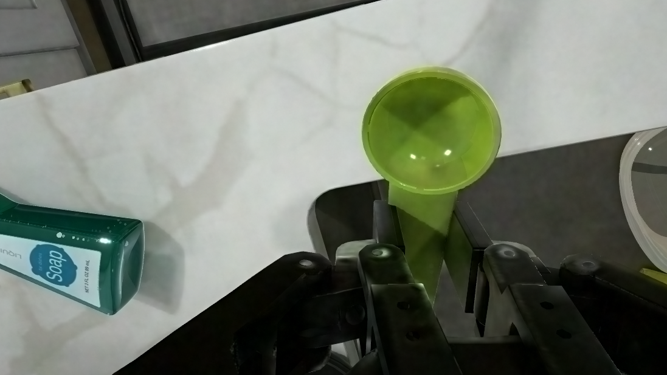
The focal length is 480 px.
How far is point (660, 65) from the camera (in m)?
0.214
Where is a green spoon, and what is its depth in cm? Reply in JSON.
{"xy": [414, 142], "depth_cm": 15.9}
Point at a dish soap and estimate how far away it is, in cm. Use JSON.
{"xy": [61, 258], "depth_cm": 25.0}
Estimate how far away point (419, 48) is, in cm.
22.2
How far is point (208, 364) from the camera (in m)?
0.083
